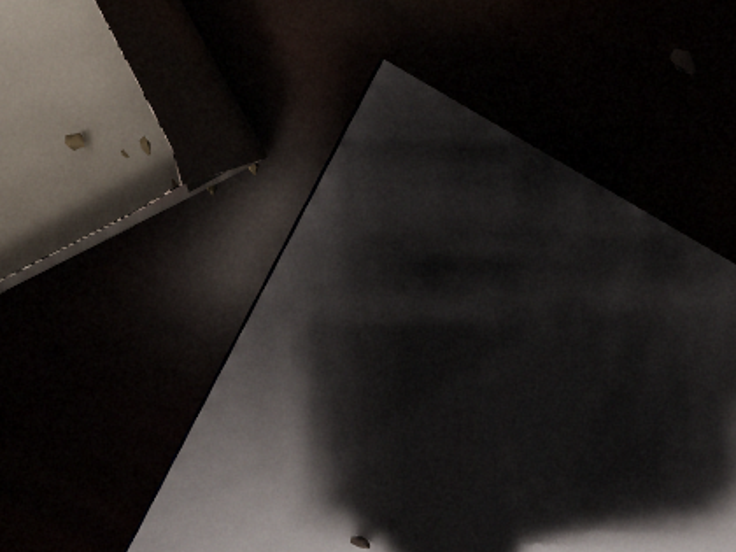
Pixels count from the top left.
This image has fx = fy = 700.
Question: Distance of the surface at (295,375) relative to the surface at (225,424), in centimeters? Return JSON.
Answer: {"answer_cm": 2.3}

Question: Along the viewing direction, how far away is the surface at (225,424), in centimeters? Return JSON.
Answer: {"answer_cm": 17.5}

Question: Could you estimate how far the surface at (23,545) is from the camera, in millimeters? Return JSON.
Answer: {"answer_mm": 193}

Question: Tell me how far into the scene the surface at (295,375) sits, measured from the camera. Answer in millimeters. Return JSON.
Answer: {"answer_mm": 171}

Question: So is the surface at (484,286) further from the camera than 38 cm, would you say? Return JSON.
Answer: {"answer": false}

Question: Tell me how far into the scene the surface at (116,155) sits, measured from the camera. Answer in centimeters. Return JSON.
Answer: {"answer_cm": 15.9}

